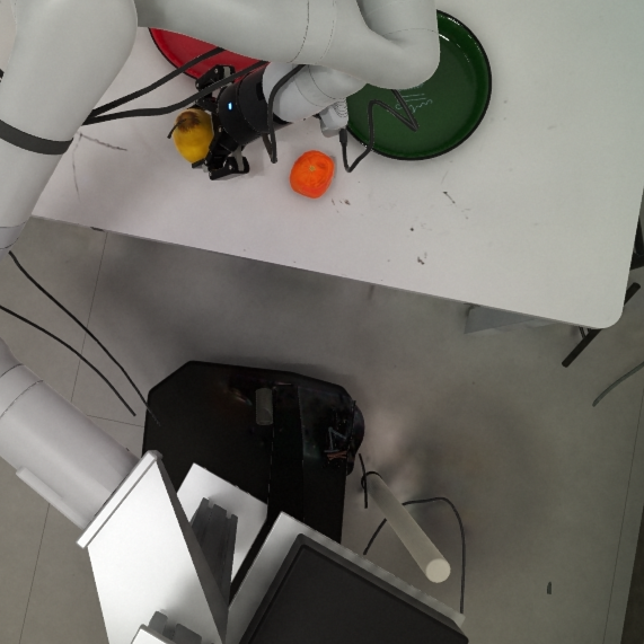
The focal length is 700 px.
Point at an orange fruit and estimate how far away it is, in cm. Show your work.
Location: (314, 169)
Endpoints: (301, 195), (322, 152)
Size in pixels = √((322 - 301)² + (195 - 152)²) = 48 px
Actual size ≈ 6.8 cm
Distance from the camera = focal length × actual size / size in pixels = 700 × 6.8 / 48 = 99.2 cm
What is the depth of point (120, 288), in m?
1.61
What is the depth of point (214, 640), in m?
0.71
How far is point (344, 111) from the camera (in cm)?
83.8
